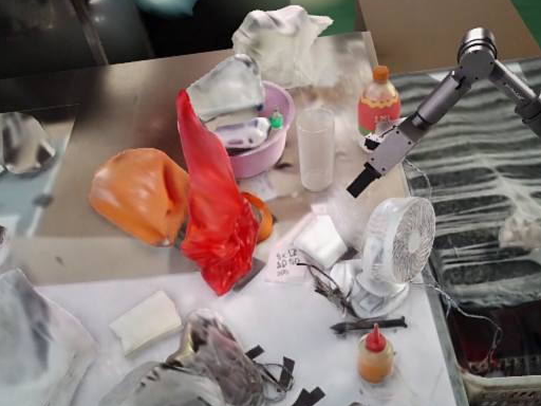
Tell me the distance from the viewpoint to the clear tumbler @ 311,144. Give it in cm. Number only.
114.8
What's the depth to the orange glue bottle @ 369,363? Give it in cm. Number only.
88.9
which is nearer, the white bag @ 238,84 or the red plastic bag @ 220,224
red plastic bag
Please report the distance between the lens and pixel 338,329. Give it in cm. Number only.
101.7
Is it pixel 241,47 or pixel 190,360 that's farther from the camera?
pixel 241,47
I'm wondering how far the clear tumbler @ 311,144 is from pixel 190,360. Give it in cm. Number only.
51.8
